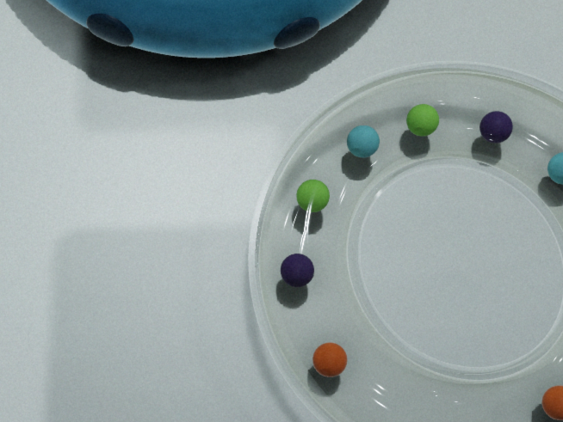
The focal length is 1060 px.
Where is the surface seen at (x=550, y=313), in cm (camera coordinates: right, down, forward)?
(5.5, 2.1, 22.0)

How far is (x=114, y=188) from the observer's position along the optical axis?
217mm

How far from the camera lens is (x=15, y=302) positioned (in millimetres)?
207

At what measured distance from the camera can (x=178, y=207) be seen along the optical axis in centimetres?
21.7

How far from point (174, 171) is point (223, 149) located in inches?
0.45

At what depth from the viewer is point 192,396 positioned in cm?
20.6

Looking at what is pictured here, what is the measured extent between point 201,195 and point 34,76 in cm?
4.4

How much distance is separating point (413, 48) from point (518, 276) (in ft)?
0.180

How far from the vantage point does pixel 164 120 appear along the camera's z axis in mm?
223

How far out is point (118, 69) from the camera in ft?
0.739

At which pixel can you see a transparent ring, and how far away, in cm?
(421, 419), 18.7 cm

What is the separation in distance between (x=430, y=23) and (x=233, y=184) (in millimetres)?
58

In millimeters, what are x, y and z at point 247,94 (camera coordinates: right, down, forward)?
(-7, -25, 227)

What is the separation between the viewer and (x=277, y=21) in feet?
0.692

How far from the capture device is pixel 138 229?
0.215 metres
